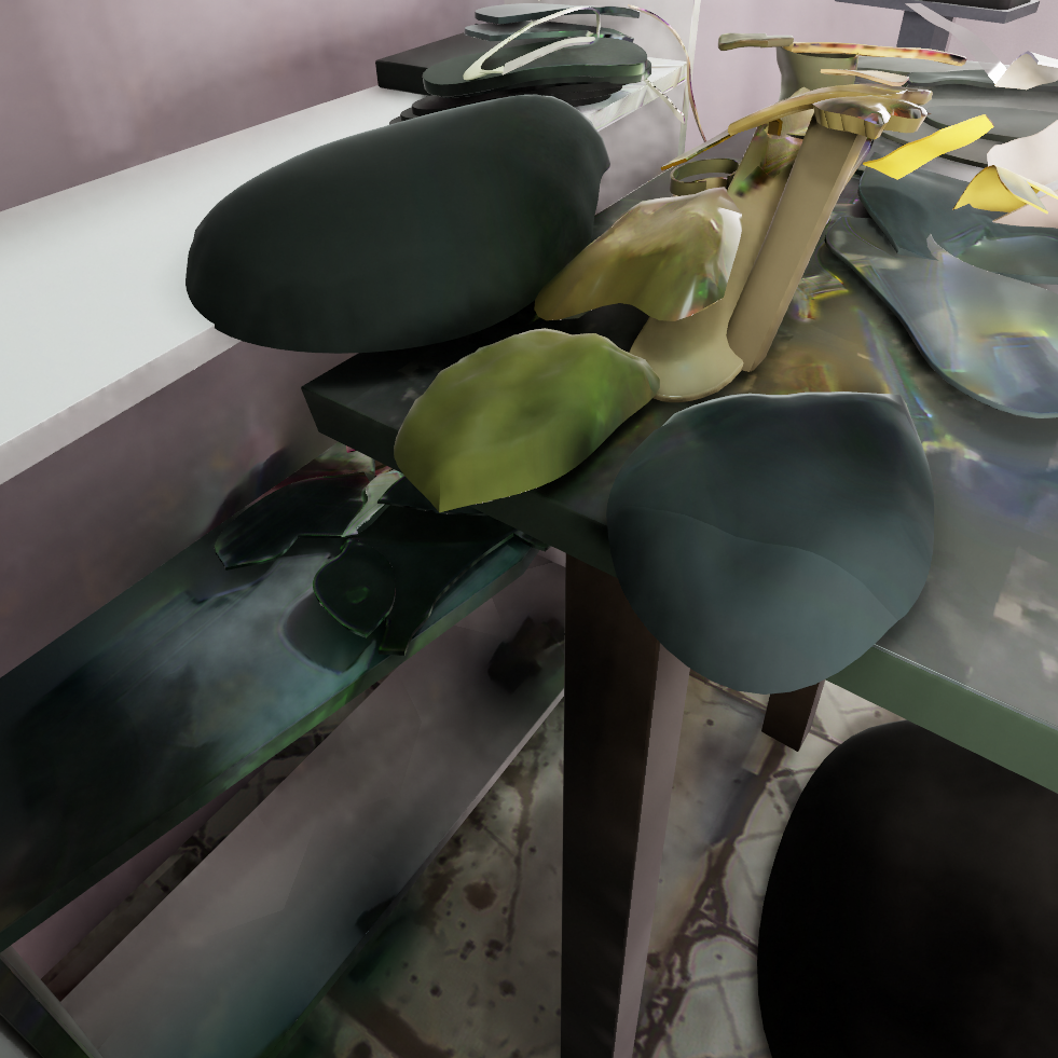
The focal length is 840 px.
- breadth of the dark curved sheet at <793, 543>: 11.1 cm
